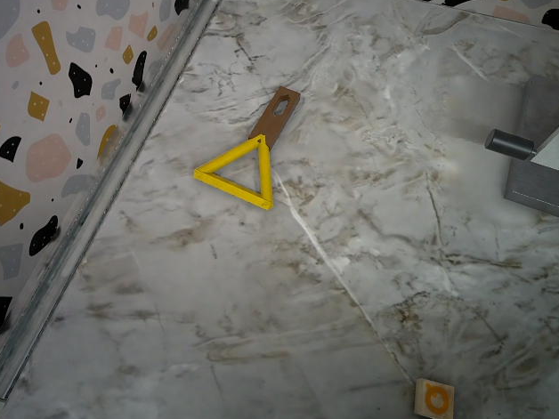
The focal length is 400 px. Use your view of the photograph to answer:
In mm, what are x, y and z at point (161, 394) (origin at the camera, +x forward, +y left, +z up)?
(357, 105, -165)

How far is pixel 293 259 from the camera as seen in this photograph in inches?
16.22

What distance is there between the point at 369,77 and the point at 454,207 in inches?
7.88

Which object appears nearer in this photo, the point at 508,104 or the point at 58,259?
the point at 58,259

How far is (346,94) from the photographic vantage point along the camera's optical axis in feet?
1.65

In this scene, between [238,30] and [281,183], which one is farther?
[238,30]

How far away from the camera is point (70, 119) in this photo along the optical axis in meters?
0.44

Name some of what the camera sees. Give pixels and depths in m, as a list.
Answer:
- small wooden block [433,398]: 0.345 m

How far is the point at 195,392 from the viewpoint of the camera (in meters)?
0.36

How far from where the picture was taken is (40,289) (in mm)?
440

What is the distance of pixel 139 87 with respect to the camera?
548 millimetres

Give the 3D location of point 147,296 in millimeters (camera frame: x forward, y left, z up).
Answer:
(393, 130, -86)

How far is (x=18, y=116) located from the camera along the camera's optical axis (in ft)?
1.23

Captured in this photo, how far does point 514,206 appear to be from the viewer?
0.44 metres

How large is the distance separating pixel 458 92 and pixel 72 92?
1.512 ft

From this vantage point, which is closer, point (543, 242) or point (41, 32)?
point (41, 32)

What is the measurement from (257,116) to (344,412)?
33.2 cm
